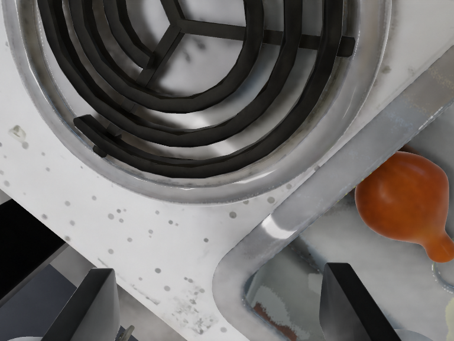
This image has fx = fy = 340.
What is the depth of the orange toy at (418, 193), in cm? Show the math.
Actual span ≈ 4.3 cm
Endpoints: (396, 240), (434, 163)
Span in the image = √((434 − 396)² + (240 − 163)²) = 86 px
Distance from the camera = focal length × actual span / span in the image = 340 × 4.3 / 86 = 17.0 cm
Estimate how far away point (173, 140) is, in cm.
11.8
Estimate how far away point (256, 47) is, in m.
0.10
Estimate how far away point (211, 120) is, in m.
0.12
